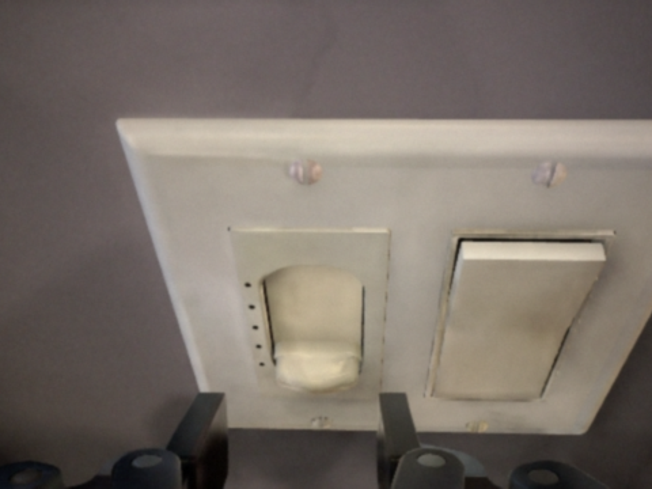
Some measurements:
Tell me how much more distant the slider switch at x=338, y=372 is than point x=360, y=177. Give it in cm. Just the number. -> 4.1
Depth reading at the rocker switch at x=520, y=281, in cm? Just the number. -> 14.0
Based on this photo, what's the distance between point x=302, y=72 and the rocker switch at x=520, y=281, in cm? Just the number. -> 6.4
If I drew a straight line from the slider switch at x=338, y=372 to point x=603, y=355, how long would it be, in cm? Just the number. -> 6.7
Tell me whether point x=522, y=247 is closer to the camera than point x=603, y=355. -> Yes
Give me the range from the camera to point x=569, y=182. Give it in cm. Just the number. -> 12.5
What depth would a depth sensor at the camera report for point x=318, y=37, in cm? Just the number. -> 11.0
